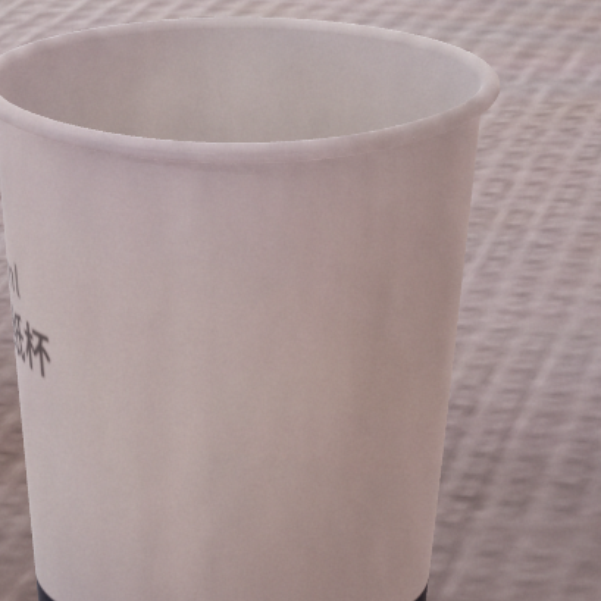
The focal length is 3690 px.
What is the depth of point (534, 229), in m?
0.757
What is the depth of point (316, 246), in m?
0.497
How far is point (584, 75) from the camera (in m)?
0.882
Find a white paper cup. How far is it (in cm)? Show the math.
Position in the image: (202, 371)
Edge pixels: (13, 335), (455, 335)
Span in pixels = 455 - 13 = 442 px
Real span: about 6.2 cm
Distance = focal length * real span / span in pixels = 3690 * 6.2 / 442 = 51.8 cm
